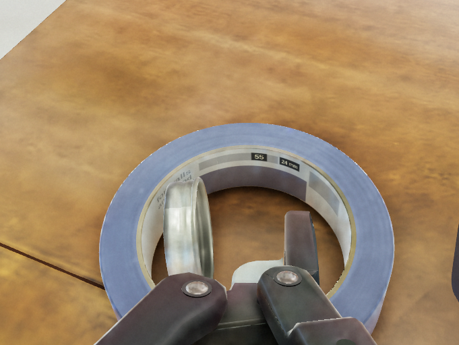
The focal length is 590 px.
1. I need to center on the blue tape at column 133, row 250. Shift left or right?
left
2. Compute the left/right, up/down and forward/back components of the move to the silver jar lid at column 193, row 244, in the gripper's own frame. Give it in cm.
5.7 to the left, 1.4 down and 2.7 forward
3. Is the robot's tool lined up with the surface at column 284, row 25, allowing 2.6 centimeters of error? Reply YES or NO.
NO
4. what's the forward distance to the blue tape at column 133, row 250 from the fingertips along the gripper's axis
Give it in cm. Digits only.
3.8
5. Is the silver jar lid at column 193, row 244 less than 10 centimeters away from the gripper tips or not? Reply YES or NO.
YES
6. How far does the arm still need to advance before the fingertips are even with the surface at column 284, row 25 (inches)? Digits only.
7.8
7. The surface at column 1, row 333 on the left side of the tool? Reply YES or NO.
YES
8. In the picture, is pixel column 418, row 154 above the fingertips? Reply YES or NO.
YES
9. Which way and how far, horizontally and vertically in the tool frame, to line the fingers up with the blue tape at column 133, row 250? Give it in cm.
8.0 to the left and 2.2 down
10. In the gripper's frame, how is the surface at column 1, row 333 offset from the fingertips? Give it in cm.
13.1 to the left, 5.6 down and 3.6 forward
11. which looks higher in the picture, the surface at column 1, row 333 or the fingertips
the fingertips
